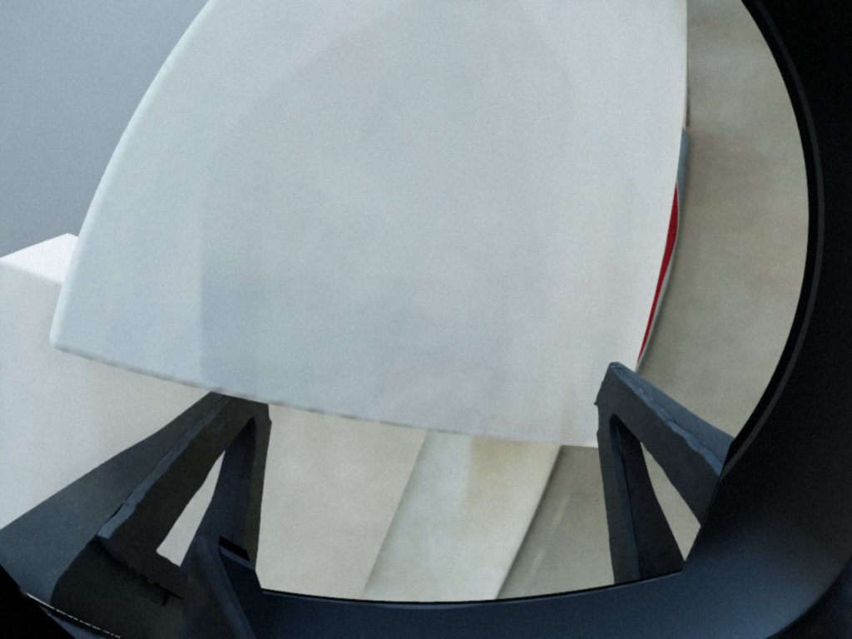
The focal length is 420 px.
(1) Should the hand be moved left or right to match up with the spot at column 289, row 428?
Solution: Pretty sure it's left.
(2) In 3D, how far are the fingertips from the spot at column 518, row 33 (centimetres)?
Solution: 9 centimetres in a straight line.
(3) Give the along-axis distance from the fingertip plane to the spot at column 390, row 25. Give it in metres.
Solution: Around 0.01 metres forward.
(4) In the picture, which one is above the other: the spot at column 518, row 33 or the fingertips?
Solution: The spot at column 518, row 33 appears above the fingertips in the picture.
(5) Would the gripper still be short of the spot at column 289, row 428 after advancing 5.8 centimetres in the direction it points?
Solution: Nope
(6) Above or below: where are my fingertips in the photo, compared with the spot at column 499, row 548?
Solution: In the photo, the fingertips are above the spot at column 499, row 548.
